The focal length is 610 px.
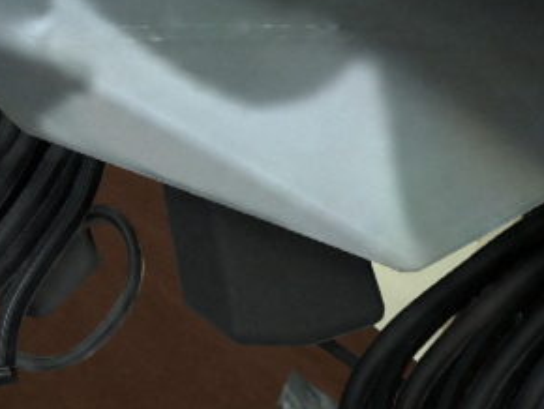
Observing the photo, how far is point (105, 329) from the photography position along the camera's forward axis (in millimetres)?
184

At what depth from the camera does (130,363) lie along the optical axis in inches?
37.78

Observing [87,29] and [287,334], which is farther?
[287,334]

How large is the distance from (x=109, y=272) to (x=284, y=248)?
1023 mm

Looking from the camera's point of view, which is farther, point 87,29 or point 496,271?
point 496,271

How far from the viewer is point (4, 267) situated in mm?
181

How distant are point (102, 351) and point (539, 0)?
0.963 metres

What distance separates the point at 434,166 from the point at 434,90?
1.2cm

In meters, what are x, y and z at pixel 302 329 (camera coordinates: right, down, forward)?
(0.007, 0.029, 0.138)

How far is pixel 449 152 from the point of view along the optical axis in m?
0.094

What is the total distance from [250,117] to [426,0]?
35 mm

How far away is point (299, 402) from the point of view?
0.705 ft

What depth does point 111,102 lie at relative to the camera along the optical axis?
92 millimetres

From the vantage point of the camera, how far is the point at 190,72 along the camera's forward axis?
0.090 m

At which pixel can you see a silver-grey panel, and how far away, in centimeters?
[261,4], 9.2 centimeters

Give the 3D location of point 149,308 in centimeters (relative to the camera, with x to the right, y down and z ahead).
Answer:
(-22.0, 18.8, 107.2)

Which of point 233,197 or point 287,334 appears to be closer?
point 233,197

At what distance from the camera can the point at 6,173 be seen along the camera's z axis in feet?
0.606
